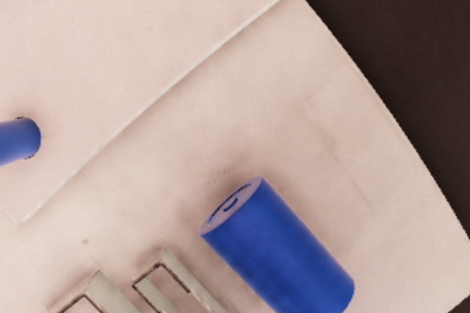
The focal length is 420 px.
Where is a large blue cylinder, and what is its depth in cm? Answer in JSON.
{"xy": [241, 241], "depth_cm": 14.0}
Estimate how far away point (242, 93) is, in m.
0.162
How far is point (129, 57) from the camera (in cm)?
14.6
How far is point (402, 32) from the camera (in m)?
0.163
